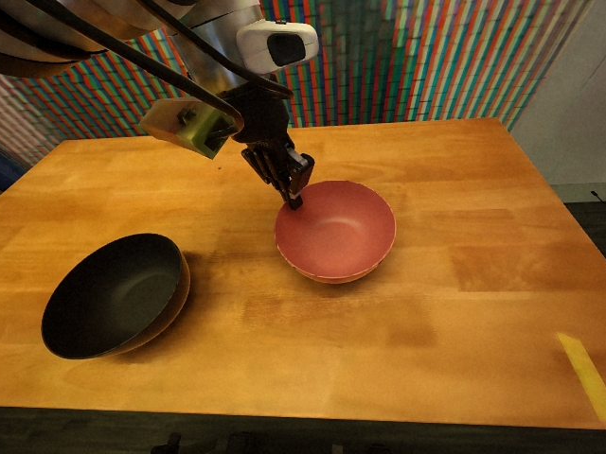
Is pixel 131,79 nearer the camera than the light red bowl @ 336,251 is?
No.

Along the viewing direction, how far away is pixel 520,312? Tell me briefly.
Roughly 0.282 m from the viewpoint.

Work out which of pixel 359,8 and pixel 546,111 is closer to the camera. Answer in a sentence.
That's pixel 359,8.

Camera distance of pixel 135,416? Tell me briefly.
0.942 m or so.

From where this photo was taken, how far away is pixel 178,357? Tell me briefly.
0.329 m, roughly.

